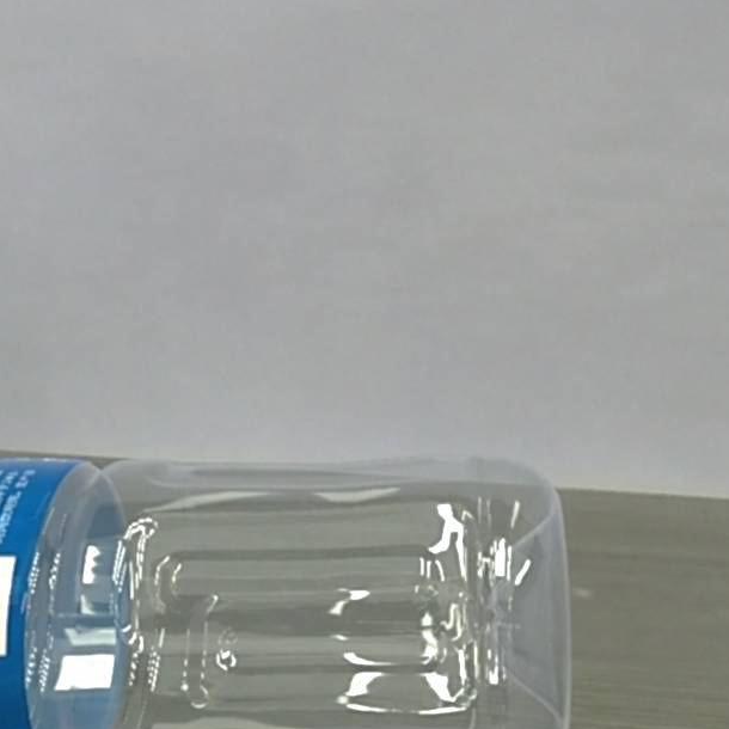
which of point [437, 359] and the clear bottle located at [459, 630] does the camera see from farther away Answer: Point [437, 359].
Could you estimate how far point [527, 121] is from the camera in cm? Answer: Roughly 40 cm.
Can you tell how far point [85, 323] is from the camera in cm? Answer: Roughly 46 cm.
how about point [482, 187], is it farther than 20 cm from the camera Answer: Yes.
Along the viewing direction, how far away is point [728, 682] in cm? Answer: Roughly 28 cm.
